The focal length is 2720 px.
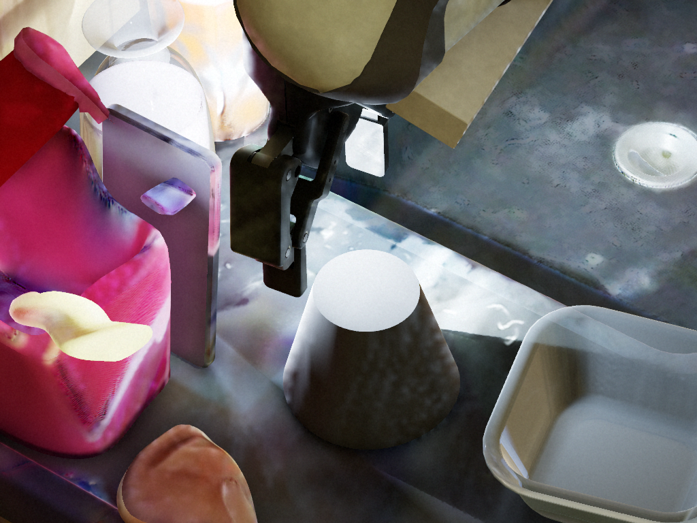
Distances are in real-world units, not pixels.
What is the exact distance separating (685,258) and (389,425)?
0.32 meters

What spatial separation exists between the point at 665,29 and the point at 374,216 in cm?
34.8

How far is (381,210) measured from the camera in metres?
1.69

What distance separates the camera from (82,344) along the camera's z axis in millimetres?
1294

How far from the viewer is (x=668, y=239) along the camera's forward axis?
5.505 feet

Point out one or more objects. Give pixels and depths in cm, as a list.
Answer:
- pale yellow utensil (107,337): 128.2 cm
- tapered cylinder (376,355): 139.8 cm

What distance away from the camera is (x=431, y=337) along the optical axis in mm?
1420

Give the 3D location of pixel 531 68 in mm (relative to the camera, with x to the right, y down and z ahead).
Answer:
(120, -126, 1781)

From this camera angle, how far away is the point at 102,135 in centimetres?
141.1

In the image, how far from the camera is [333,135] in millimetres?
1289

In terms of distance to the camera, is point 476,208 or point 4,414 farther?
point 476,208

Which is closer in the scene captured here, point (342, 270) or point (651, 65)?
point (342, 270)

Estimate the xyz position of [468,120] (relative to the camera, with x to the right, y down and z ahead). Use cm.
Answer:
(5.2, -6.2, 118.7)

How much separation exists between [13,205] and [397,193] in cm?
32.4

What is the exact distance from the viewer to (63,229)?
4.701 ft

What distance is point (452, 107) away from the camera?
1.19 meters

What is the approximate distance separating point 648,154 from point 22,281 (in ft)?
1.58

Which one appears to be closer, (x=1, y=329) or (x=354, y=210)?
(x=1, y=329)
